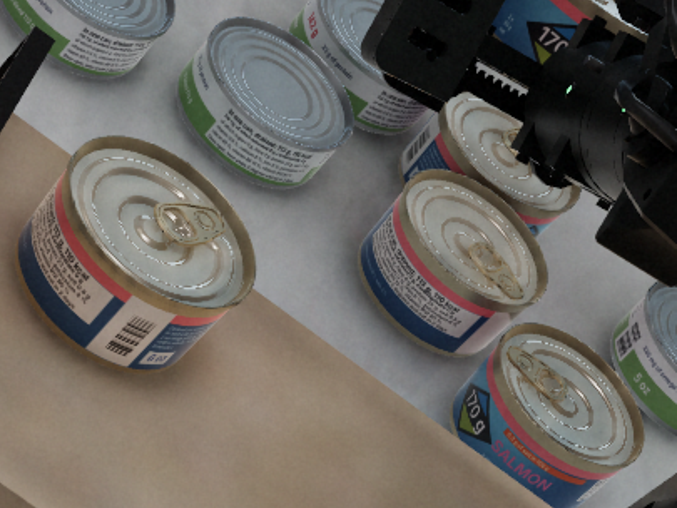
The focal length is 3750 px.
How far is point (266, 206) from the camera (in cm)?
182.3
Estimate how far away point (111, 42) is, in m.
1.79
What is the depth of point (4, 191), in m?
1.47
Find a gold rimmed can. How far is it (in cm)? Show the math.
Position in the image: (151, 259)
Opposite edges: (57, 181), (207, 331)
Size in pixels = √((207 - 57)² + (331 - 181)²) = 212 px
Actual size ≈ 8.1 cm
Distance = focal length · actual size / size in pixels = 3750 · 8.1 / 212 = 143.3 cm
